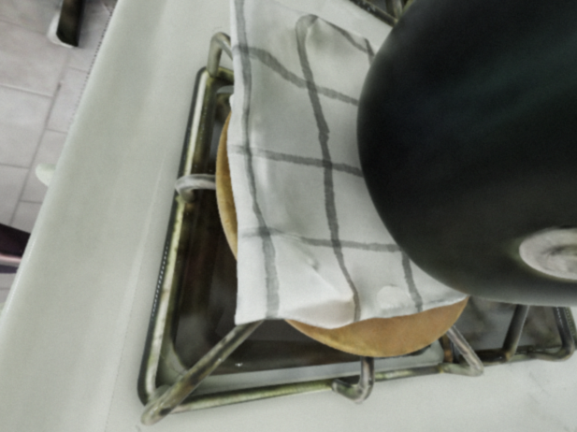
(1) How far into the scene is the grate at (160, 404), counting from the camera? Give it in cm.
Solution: around 7.5 centimeters
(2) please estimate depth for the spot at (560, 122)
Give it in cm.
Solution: around 4.7 centimeters
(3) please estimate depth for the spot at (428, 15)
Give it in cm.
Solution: around 7.6 centimeters
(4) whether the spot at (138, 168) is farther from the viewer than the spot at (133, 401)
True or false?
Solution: true
